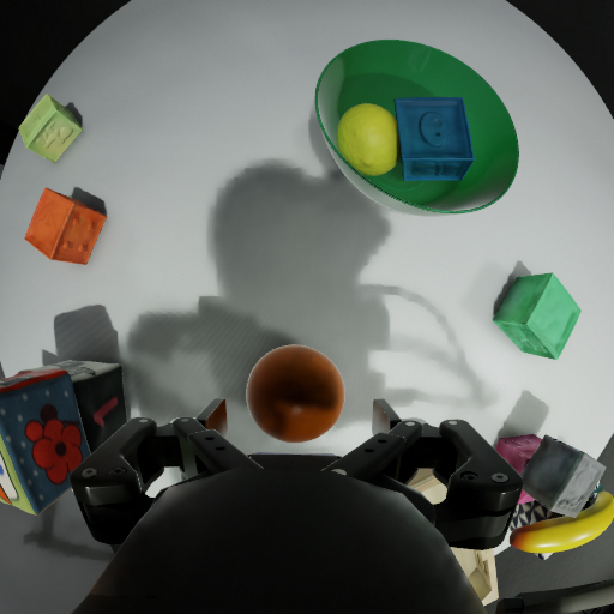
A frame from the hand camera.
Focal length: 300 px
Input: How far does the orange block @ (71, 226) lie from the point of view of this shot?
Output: 207 millimetres
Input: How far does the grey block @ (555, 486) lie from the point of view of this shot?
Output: 154 millimetres
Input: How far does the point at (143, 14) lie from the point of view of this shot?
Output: 243 millimetres
